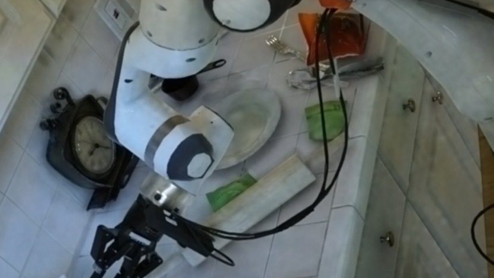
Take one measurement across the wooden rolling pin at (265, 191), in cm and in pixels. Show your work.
True span ≈ 5.7 cm
Opposite edges: (258, 181), (277, 207)
Span in the image = sqrt((277 - 258)^2 + (207 - 181)^2) = 32 px
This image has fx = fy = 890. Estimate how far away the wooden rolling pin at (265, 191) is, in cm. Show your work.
Depth = focal length * true span / span in the image = 890 * 5.7 / 32 = 158.5 cm
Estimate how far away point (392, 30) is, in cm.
111.5
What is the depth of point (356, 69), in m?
1.70
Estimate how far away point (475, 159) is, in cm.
212.8
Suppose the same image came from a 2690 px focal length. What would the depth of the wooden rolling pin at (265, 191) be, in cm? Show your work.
Depth = focal length * true span / span in the image = 2690 * 5.7 / 32 = 479.2 cm
